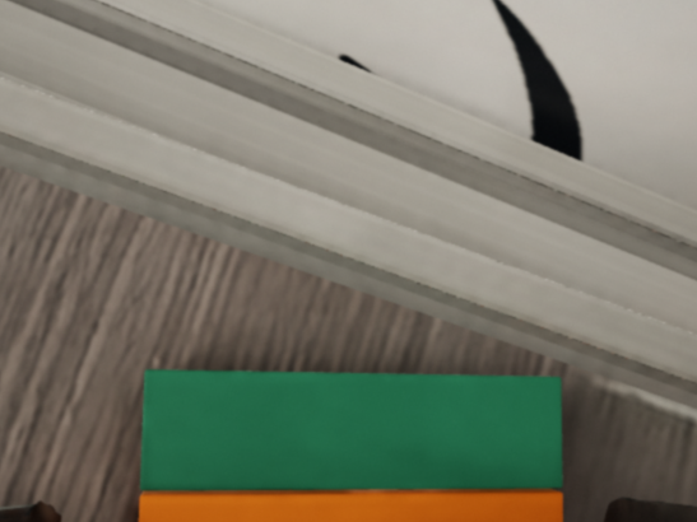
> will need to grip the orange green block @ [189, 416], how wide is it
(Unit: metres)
0.017 metres
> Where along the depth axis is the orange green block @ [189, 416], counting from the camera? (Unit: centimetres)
11.4 centimetres
